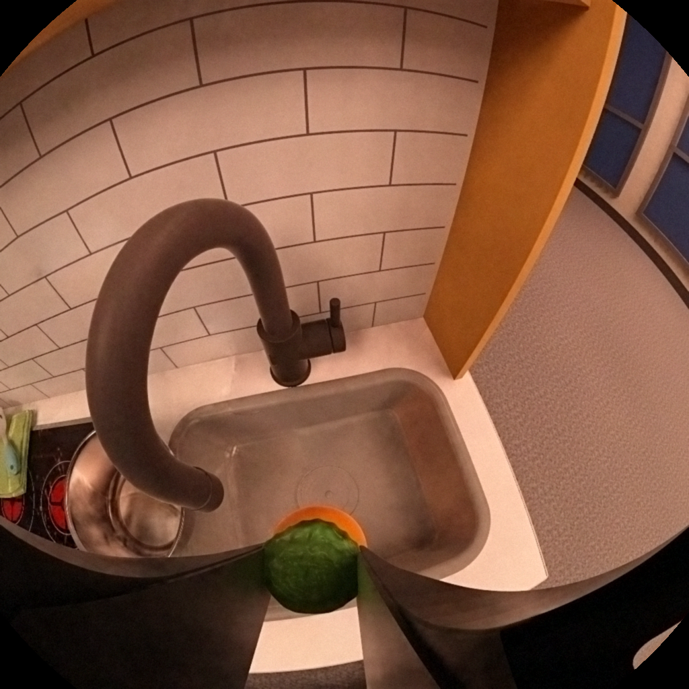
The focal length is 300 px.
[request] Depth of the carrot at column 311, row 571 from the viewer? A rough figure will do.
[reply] Approximately 3 in.
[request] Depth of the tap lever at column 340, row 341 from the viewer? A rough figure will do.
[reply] Approximately 9 in.
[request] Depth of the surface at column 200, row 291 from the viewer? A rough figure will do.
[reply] Approximately 8 in.
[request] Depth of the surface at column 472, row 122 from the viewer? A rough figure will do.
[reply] Approximately 5 in.
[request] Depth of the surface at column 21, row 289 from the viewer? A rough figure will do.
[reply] Approximately 5 in.
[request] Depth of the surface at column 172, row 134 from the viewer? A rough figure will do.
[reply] Approximately 4 in.
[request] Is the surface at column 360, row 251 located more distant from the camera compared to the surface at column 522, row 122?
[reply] Yes.
